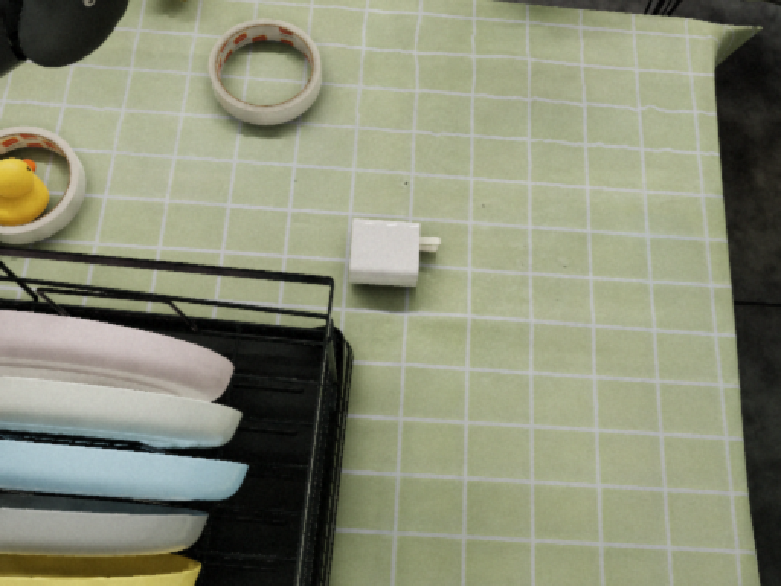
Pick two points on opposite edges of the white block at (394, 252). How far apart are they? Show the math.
True size ≈ 4.8 cm
Opposite edges: (392, 285), (397, 221)
Size in pixels = √((397 - 392)² + (285 - 221)²) = 64 px
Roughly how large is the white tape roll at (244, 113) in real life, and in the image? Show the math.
True size ≈ 9.0 cm
Opposite edges: (209, 71), (321, 71)
Size in pixels = 321 - 209 = 112 px
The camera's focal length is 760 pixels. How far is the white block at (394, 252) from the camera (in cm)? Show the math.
Distance = focal length · true size / size in pixels = 760 · 4.8 / 64 = 57.0 cm
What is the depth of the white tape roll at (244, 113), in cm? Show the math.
Distance = focal length · true size / size in pixels = 760 · 9.0 / 112 = 61.1 cm
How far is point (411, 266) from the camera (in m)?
0.553
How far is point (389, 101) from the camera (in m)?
0.632
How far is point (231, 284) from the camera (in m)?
0.570
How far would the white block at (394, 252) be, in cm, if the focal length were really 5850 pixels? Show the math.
Distance = focal length · true size / size in pixels = 5850 · 4.8 / 64 = 438.8 cm
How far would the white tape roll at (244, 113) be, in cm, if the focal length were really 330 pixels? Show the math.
Distance = focal length · true size / size in pixels = 330 · 9.0 / 112 = 26.5 cm
